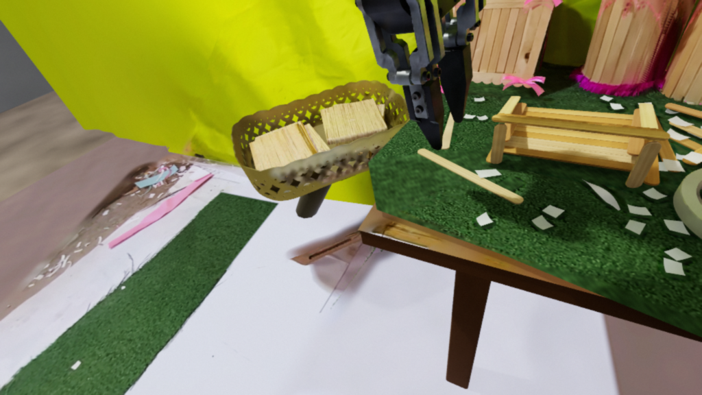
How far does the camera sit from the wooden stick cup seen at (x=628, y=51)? 0.32 m
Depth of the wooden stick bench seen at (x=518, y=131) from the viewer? 0.32 m
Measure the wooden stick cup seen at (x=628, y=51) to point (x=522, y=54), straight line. 0.09 m
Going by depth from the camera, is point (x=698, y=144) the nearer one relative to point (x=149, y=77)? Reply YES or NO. YES
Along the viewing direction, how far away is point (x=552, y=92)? 0.37 m
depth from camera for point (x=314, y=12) 0.54 m
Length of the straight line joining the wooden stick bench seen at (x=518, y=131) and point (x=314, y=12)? 0.40 m
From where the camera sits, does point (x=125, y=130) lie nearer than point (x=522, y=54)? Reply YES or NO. NO
